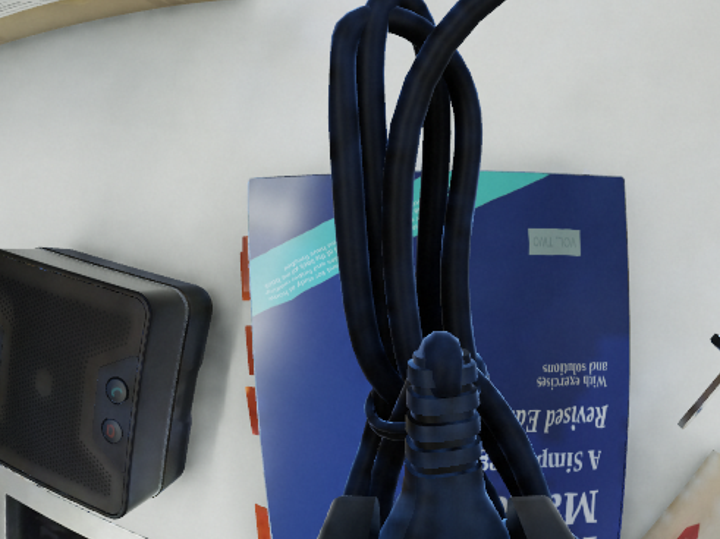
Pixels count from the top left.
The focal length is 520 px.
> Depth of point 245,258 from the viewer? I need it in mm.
Close to 256mm.
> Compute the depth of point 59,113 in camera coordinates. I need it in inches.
Roughly 12.4in from the viewpoint.
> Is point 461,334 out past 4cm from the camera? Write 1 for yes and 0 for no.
1
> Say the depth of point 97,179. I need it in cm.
Its depth is about 30.8cm.
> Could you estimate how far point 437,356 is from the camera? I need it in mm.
It's about 61mm away.
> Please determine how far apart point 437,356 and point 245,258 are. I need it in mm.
Around 207mm, point to point.
